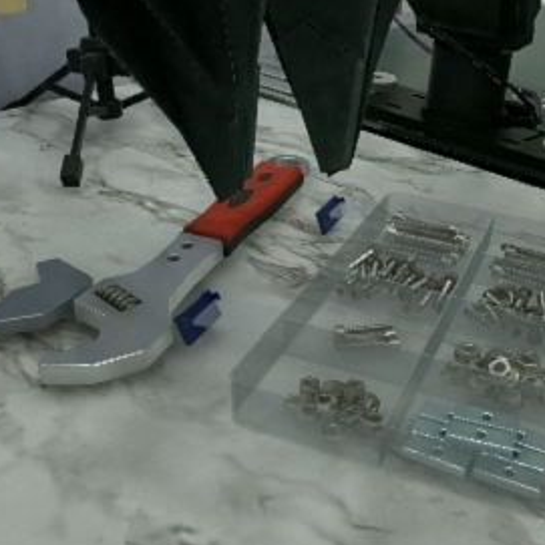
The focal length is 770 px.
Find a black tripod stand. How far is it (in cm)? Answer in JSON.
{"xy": [91, 69], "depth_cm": 52.4}
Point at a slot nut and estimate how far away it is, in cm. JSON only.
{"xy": [459, 431], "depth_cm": 28.4}
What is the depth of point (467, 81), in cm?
58.0
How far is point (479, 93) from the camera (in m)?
0.58
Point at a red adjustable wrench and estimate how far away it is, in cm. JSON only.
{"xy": [141, 318], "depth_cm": 33.3}
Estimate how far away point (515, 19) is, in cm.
54.2
